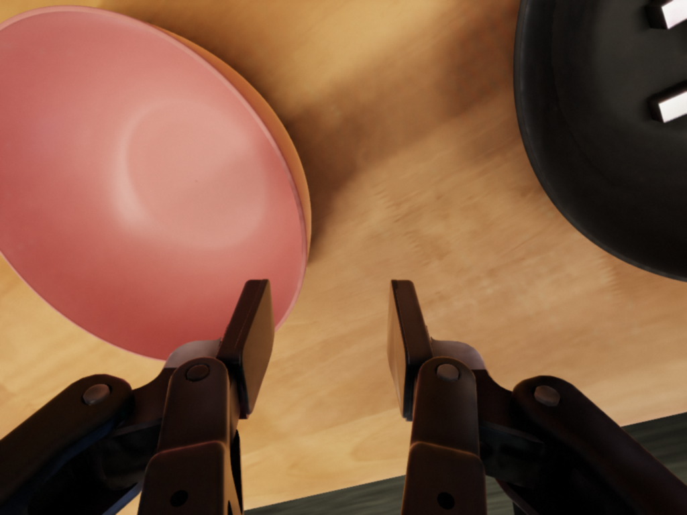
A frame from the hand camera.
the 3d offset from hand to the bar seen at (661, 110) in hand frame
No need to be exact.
right 13 cm; up 5 cm; forward 6 cm

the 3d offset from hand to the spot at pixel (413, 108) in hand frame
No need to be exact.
right 4 cm; up 5 cm; forward 10 cm

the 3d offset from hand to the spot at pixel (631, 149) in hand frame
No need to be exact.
right 13 cm; up 3 cm; forward 7 cm

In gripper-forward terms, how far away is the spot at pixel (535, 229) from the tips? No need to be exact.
9 cm

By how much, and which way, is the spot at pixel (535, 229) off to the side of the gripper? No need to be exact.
right 11 cm

